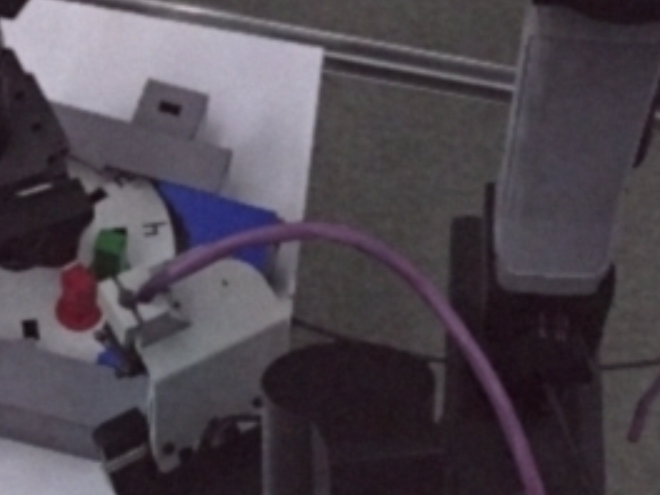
Tell which is farther away: the red peg at (71, 311) or pixel (568, 98).
Answer:
the red peg at (71, 311)
Check the photo: how much farther is pixel (81, 83) than pixel (278, 333) (centimeters)? Roughly is fine. Say it as you would aloud.
Answer:
thirty-three centimetres
How far into the scene is pixel (256, 328), counting from the camera (centimeters)? Roughly is fine. Say it as you would aloud.
Answer:
forty-four centimetres
Is pixel (148, 346) or is pixel (101, 378) the farther one from the camera?
Answer:
pixel (101, 378)
Find the depth of pixel (453, 278). Answer in centimeters. Roughly is fine. Say it as you would aloud.
Answer:
seventy-four centimetres
Length of the straight line joining the red peg at (71, 311) and pixel (81, 83) (centimeters)? Roughly is fine. Say it as you would aloud.
Answer:
twenty centimetres
